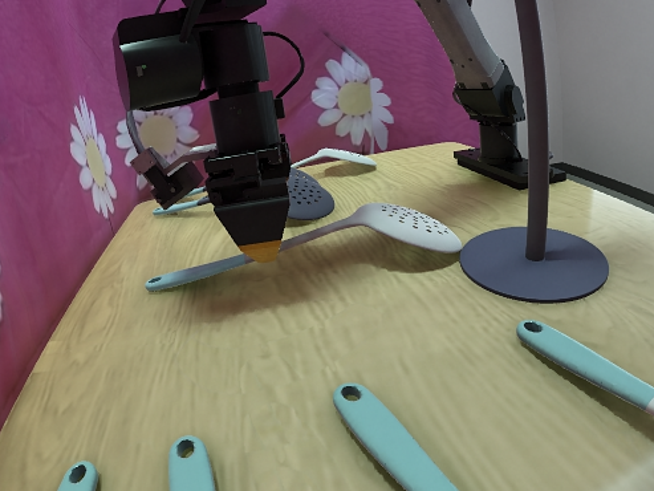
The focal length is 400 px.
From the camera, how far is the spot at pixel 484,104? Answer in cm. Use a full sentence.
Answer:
Measured from the camera, the spot at pixel 484,104 is 52.3cm away.
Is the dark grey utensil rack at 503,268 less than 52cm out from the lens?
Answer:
Yes.
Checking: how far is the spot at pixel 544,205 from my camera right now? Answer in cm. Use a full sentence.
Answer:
The spot at pixel 544,205 appears at a camera distance of 30.7cm.
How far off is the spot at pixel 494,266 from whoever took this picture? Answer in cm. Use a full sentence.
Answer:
The spot at pixel 494,266 appears at a camera distance of 33.4cm.
